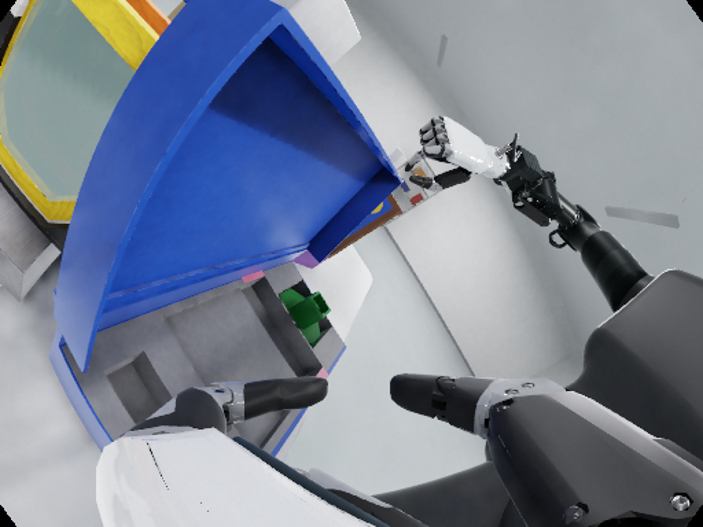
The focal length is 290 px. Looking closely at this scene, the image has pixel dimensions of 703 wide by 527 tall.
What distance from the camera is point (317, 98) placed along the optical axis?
0.127 m

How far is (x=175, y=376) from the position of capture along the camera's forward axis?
154 millimetres

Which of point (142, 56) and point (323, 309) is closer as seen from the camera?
point (142, 56)

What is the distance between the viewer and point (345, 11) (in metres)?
0.066

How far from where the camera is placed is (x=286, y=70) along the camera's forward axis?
0.095 m

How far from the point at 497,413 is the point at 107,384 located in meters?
0.178

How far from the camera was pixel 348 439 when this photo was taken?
1546 millimetres

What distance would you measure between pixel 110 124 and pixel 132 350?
138 mm

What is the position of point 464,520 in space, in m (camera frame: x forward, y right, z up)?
(0.193, 0.111, -0.252)

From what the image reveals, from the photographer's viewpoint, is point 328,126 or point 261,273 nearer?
point 328,126

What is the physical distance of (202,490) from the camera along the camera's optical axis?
0.068 feet

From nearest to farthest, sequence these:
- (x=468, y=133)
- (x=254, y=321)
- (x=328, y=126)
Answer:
(x=328, y=126) → (x=254, y=321) → (x=468, y=133)

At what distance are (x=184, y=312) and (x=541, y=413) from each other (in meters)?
0.227

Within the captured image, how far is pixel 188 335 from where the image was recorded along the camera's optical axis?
19.1cm

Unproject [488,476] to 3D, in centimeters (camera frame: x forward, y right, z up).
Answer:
(22.3, 14.1, -22.0)

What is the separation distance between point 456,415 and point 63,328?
15.6 centimetres

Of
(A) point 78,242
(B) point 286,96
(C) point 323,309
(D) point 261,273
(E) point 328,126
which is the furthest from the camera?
(C) point 323,309

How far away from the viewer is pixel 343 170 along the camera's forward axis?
248 mm

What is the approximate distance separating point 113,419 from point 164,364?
53 mm

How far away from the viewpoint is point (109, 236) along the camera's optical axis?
61 millimetres

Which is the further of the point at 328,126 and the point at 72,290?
the point at 328,126

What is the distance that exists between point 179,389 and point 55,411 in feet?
0.293

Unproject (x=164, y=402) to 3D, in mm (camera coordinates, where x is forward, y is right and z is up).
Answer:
(148, -121, -90)
